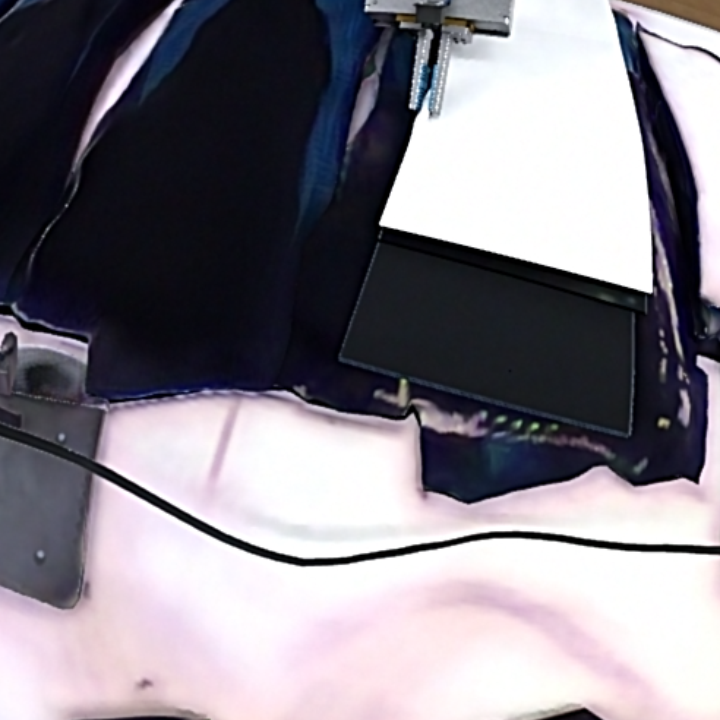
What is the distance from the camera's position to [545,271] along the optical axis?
0.469 meters

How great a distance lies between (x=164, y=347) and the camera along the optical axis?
0.488 meters

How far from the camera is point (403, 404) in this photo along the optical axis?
472 mm

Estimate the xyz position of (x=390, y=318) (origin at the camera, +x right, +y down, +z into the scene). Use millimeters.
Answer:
(25, -35, 465)

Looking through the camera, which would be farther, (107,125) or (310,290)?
(107,125)

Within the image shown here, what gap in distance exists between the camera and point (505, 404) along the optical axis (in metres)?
0.443

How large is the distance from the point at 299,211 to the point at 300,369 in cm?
15.3

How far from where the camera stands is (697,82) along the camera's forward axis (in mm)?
543

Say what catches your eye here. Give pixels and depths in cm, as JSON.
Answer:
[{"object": "white paper", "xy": [564, 180], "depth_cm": 47.2}]

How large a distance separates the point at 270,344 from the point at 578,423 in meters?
0.272

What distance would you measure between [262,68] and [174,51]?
13.0cm

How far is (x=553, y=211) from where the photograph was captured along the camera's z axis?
0.461 meters

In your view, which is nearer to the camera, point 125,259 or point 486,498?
point 486,498

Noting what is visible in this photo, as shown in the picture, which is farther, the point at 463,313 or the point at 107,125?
the point at 107,125

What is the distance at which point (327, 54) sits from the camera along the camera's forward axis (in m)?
0.581

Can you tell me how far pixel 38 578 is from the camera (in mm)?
426

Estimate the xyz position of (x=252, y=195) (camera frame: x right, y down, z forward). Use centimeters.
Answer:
(-10.5, -15.8, 51.7)

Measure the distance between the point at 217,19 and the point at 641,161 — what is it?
0.546m
